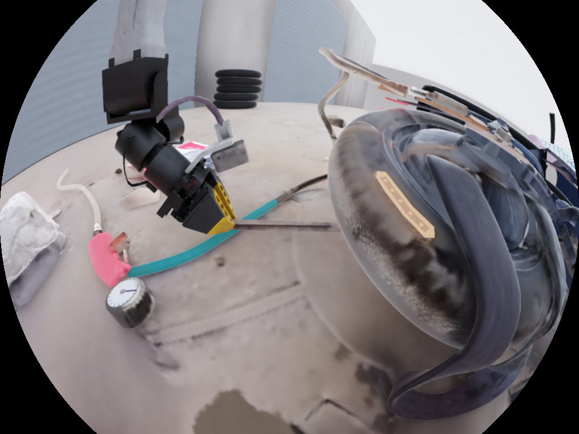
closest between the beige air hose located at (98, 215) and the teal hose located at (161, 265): teal hose
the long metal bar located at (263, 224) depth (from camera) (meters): 0.30
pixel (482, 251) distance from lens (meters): 0.08
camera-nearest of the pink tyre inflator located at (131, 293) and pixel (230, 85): pink tyre inflator located at (131, 293)
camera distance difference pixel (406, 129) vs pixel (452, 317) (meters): 0.15
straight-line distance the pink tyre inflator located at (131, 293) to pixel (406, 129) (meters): 0.41
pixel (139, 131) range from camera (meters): 0.18
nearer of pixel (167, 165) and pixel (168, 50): pixel (167, 165)
